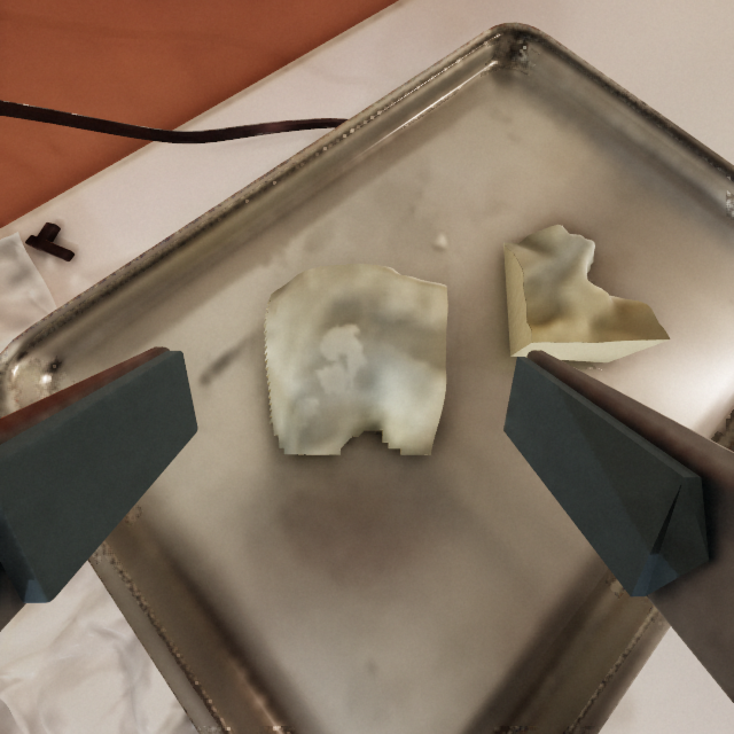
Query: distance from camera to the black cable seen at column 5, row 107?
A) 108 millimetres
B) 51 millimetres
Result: A) 108 millimetres
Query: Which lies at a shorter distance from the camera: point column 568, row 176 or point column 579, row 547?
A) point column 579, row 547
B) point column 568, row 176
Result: A) point column 579, row 547
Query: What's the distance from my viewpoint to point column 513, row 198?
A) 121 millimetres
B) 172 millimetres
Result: B) 172 millimetres
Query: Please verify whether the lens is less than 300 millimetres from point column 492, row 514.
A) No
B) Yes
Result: B) Yes
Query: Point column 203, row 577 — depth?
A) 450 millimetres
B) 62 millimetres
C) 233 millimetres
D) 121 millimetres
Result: D) 121 millimetres
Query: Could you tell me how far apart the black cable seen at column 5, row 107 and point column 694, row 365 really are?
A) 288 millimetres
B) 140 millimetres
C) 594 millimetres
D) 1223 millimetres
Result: A) 288 millimetres
